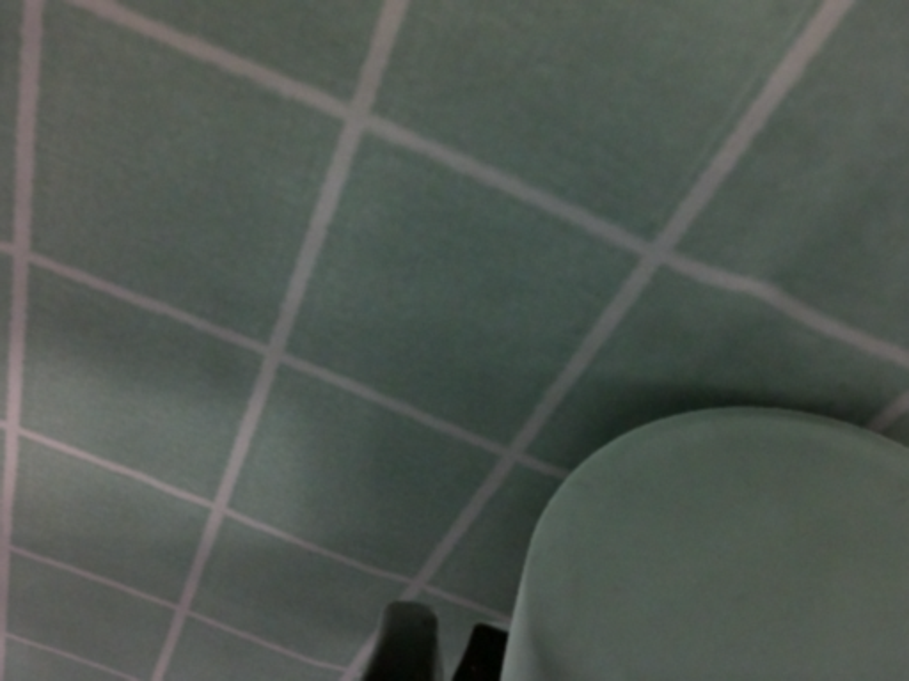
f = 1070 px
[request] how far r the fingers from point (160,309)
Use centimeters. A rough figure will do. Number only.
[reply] 10
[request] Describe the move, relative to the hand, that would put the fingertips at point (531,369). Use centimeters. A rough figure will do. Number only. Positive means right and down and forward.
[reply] [-3, -2, 4]
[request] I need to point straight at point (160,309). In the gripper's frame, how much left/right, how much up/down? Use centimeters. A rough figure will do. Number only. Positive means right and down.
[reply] [-9, -2]
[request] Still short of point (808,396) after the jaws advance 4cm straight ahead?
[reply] no
